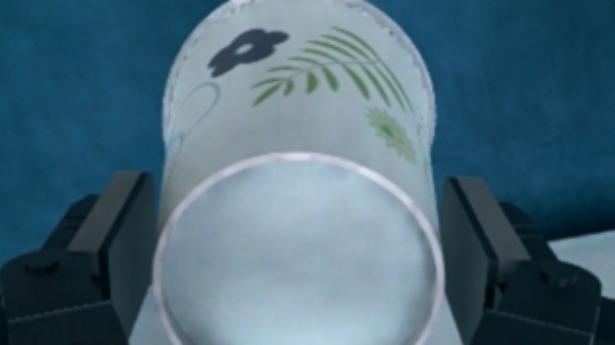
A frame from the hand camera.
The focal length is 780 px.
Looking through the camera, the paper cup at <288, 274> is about 5.4 in away.
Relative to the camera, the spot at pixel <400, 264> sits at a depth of 5.4 in.
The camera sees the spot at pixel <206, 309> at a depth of 5.5 in.
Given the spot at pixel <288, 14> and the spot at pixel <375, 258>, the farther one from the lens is the spot at pixel <288, 14>.
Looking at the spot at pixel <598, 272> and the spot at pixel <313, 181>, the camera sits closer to the spot at pixel <313, 181>.
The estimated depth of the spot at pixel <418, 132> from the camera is 6.3 in.
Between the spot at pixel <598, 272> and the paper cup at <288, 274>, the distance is 8.3 in.
